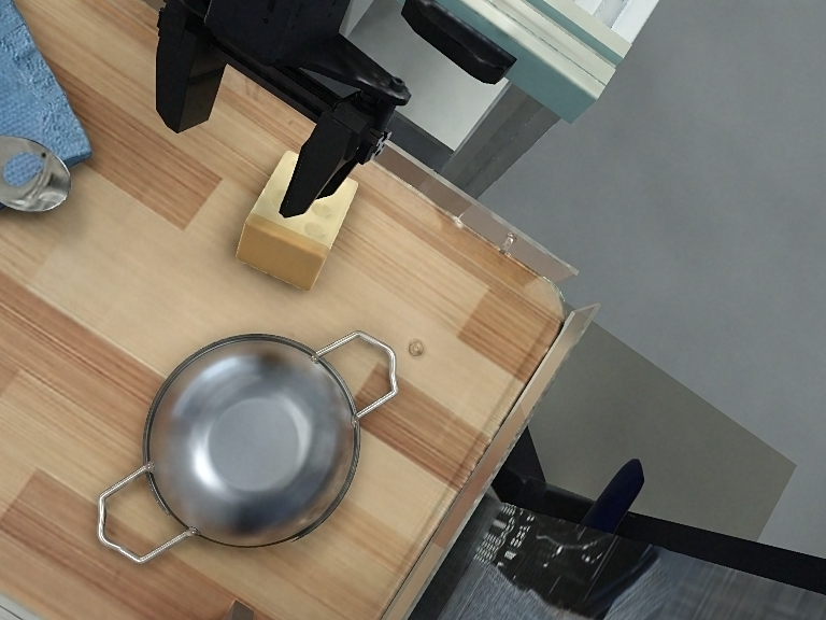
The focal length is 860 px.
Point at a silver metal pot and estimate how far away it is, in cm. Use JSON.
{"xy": [212, 453], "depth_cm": 34.8}
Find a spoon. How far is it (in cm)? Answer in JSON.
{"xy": [28, 196], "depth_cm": 36.8}
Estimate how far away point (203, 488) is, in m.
0.348
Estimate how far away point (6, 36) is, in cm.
37.7
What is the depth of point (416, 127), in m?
0.778
